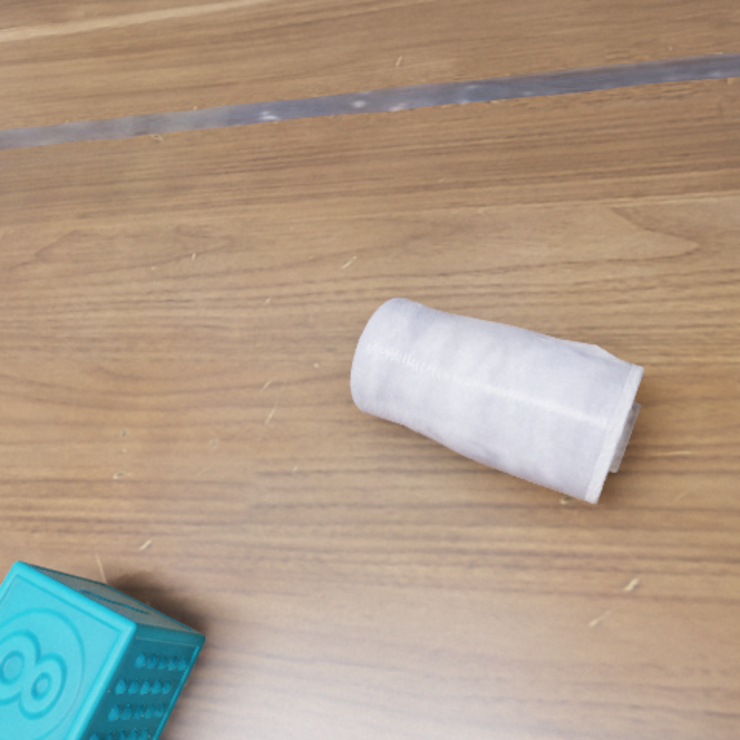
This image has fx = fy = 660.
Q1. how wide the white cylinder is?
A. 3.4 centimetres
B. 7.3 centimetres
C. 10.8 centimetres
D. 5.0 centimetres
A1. D

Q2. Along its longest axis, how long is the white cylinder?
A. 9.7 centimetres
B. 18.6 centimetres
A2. A

